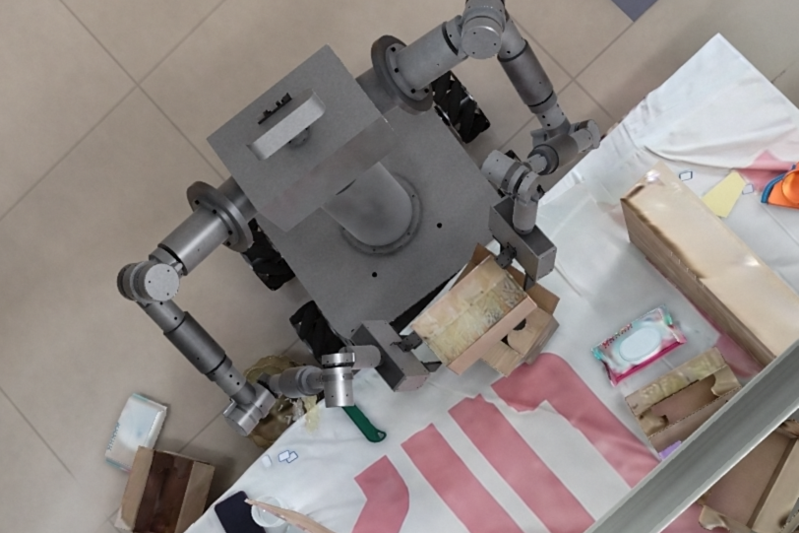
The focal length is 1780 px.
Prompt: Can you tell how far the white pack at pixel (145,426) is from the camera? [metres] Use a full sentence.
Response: The white pack at pixel (145,426) appears at a camera distance of 4.47 metres.

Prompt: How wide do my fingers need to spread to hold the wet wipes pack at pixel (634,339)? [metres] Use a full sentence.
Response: The true width of the wet wipes pack at pixel (634,339) is 0.10 metres.

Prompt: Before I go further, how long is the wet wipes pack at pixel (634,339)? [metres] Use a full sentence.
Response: In the real world, the longest dimension of the wet wipes pack at pixel (634,339) is about 0.16 metres.

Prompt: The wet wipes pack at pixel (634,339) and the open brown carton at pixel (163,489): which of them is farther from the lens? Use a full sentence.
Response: As for the wet wipes pack at pixel (634,339) and the open brown carton at pixel (163,489), the farther away is the open brown carton.

